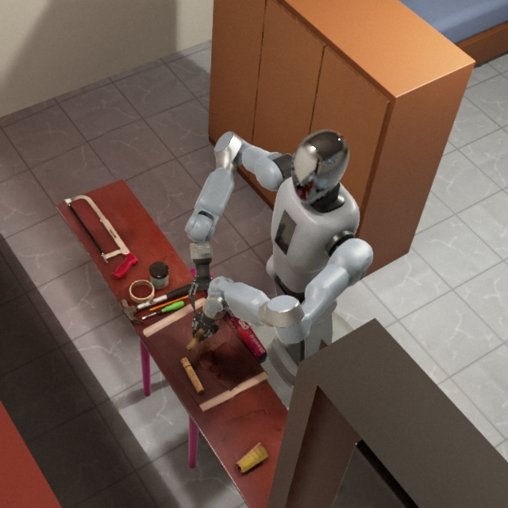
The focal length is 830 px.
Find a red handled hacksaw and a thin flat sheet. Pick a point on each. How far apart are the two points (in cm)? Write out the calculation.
Red handled hacksaw: at (130, 260), depth ≈ 311.3 cm
Thin flat sheet: at (232, 365), depth ≈ 288.1 cm
Offset across the image ≈ 53.1 cm
Depth offset = 311.3 − 288.1 = 23.2 cm
Straight-line distance = √(offset across the image² + depth offset²) = √(53.1² + 23.2²) = 57.9 cm
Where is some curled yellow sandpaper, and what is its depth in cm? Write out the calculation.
Position in the image: (255, 452)
Opposite edges: (237, 467), (265, 448)
Apparent size = √((265 − 237)² + (467 − 448)²) = 34 px
Real size ≈ 10.6 cm
Depth = focal length × real size / apparent size = 830 × 10.6 / 34 = 258.8 cm
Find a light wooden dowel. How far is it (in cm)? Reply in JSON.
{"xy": [187, 366], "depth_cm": 284.0}
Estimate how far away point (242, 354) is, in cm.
291.0
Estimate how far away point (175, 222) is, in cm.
417.9
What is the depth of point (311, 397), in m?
1.471
